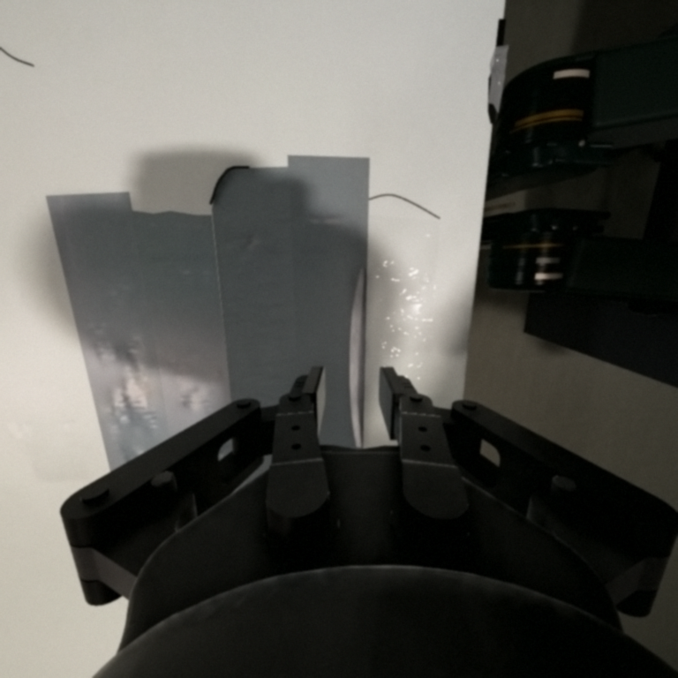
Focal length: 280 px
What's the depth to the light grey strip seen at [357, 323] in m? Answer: 0.193 m
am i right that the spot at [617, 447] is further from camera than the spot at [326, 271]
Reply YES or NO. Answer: YES
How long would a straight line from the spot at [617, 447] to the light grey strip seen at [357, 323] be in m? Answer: 1.397 m
